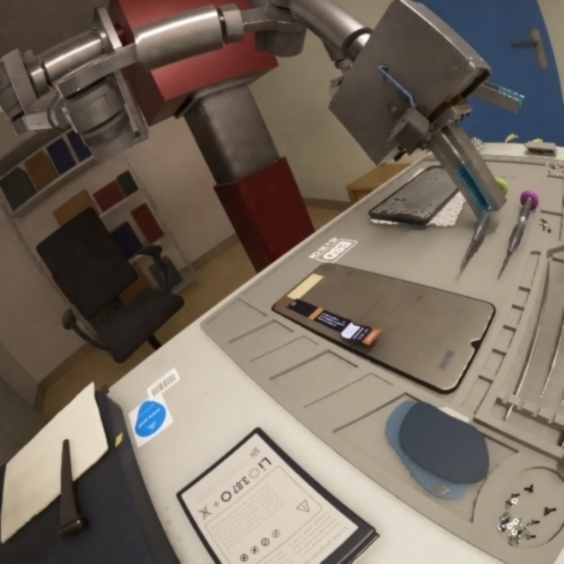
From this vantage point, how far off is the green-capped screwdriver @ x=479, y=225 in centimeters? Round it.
18
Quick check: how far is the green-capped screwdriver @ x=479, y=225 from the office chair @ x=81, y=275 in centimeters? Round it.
166
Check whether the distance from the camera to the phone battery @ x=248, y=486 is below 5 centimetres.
no
